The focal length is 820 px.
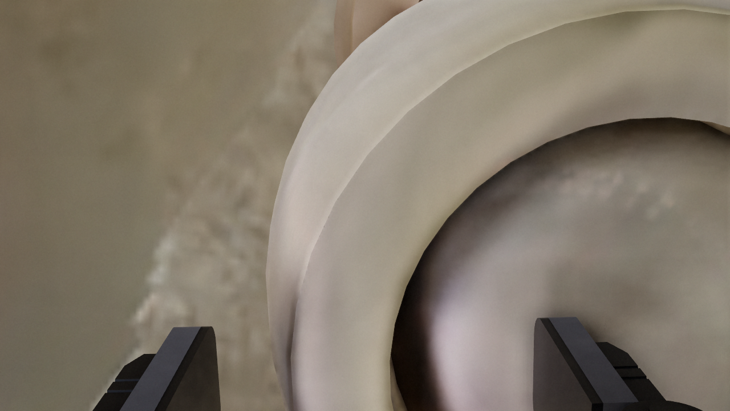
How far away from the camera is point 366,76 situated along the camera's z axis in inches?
6.31

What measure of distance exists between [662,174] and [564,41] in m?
0.04

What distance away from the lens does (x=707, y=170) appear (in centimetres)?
15.6

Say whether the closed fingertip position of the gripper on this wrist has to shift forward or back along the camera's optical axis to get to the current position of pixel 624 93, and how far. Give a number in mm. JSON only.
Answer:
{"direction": "back", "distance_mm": 18}

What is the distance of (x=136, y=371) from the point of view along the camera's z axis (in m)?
0.14

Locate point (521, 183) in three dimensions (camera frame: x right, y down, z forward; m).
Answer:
(0.030, -0.004, 0.156)

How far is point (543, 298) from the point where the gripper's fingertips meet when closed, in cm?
3.7

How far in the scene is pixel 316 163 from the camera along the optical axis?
0.15 metres

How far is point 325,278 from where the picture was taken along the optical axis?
13.9 centimetres

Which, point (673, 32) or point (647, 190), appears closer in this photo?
point (673, 32)

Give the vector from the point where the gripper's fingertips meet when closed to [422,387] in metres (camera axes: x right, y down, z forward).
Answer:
(0.009, 0.005, 0.013)

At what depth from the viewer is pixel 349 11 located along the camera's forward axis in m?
0.26

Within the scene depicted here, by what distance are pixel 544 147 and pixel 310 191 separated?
45mm

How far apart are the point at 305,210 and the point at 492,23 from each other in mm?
46

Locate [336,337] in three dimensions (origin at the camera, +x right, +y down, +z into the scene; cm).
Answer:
(-0.5, 2.3, 14.1)

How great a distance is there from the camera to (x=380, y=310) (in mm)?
140

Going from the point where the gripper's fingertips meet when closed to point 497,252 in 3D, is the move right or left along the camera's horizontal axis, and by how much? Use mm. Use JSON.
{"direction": "right", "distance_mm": 23}

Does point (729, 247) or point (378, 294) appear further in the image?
point (729, 247)

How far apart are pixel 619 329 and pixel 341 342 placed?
59 mm

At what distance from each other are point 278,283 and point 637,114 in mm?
71

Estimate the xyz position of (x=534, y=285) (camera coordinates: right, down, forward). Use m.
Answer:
(0.033, 0.016, 0.160)

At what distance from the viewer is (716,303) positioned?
0.16 meters

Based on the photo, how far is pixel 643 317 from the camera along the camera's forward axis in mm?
162

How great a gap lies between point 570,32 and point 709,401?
85mm

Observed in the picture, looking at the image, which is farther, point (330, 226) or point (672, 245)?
point (672, 245)
